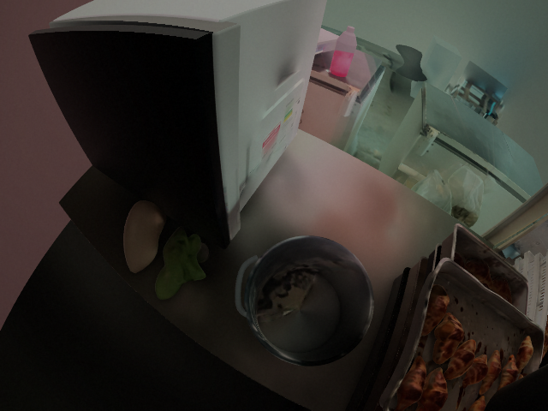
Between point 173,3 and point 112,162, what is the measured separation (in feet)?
1.36

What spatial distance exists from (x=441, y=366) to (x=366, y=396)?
0.856 feet

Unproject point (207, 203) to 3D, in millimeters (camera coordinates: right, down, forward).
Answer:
(-115, -4, 424)

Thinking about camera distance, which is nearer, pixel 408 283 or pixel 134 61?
pixel 134 61

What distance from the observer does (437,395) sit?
10.07 inches

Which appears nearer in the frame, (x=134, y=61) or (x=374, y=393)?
(x=134, y=61)

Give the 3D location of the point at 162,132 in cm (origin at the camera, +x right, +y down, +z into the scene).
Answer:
(-15.6, -10.3, 31.8)

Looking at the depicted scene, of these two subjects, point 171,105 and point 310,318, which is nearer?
point 171,105

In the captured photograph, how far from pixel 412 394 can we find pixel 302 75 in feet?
2.23

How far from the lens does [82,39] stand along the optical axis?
22.8 cm

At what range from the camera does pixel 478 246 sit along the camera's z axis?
0.46m

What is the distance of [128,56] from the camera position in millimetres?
226

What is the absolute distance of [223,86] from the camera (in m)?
0.26

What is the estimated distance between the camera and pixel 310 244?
1.505ft

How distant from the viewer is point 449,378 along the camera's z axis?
0.28 meters

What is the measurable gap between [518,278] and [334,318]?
52.4 cm

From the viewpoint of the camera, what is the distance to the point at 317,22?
17.61 inches
